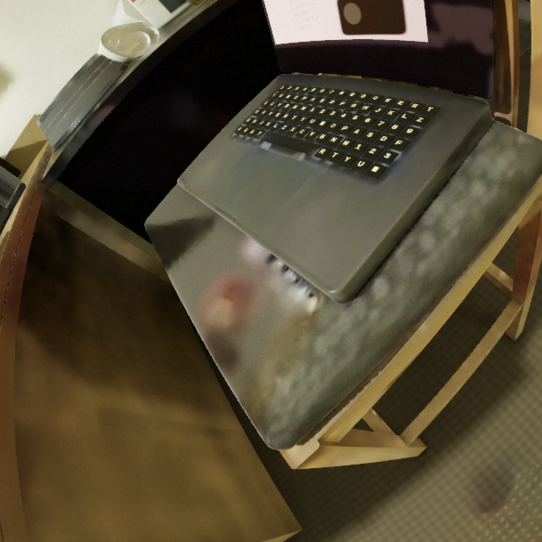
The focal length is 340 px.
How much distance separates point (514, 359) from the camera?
0.680 meters

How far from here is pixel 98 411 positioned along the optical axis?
629 millimetres

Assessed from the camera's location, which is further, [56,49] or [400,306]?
[56,49]

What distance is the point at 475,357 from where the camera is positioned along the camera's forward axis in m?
0.541

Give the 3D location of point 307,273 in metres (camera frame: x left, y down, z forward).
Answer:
(-0.030, 0.002, 0.279)

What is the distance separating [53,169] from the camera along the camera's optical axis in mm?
563

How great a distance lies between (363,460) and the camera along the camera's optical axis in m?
0.387

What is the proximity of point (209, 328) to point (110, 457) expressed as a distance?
439 mm

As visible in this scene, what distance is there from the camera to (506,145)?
0.252 metres

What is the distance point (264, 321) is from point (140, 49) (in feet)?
2.418

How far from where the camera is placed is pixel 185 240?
1.487 ft

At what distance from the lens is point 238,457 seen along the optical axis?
2.890 feet

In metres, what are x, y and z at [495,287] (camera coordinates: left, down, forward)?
(-0.605, 0.029, 0.794)

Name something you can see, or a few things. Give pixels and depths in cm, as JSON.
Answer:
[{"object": "grey microwave cover", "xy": [84, 89], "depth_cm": 58.0}, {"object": "wooden chair", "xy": [331, 382], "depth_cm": 24.9}, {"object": "paper towel roll", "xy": [134, 40], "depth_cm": 63.4}]

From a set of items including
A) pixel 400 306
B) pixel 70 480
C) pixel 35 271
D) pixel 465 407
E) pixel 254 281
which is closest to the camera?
pixel 400 306

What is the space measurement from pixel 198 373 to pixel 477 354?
88.1 centimetres

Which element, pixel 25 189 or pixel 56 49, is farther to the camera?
pixel 56 49

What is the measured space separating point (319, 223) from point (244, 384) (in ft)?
0.513
